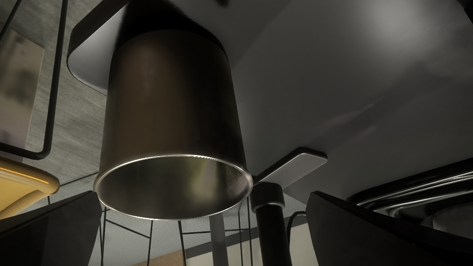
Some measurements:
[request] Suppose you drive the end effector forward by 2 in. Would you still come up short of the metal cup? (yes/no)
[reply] No
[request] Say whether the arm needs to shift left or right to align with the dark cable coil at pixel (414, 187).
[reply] right
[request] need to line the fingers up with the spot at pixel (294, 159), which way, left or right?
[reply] right
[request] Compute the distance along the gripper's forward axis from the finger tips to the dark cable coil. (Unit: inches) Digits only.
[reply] 5.0
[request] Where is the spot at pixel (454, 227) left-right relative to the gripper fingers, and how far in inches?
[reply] 9.1 to the right
